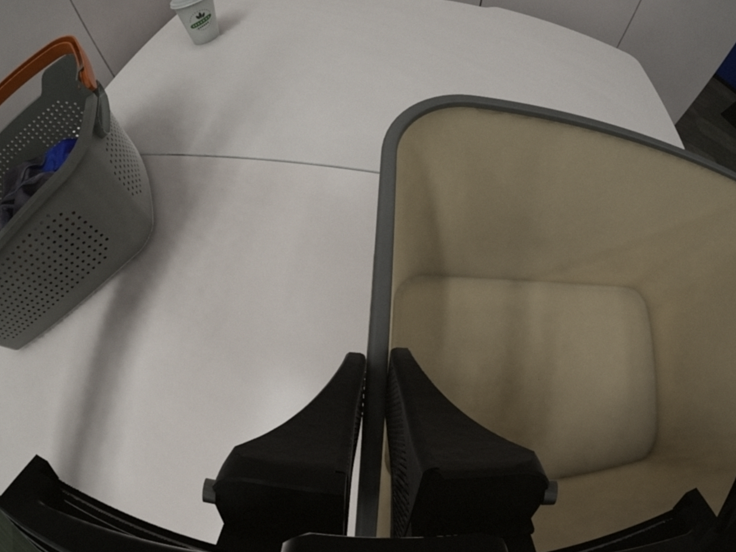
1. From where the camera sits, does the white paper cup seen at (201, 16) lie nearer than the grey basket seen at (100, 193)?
No
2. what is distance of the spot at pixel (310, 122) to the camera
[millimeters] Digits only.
430
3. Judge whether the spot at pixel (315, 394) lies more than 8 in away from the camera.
Yes
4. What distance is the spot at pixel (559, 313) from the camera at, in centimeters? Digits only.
32.6
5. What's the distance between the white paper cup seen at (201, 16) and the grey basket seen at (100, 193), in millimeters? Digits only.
473
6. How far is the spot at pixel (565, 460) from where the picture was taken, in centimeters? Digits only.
26.8
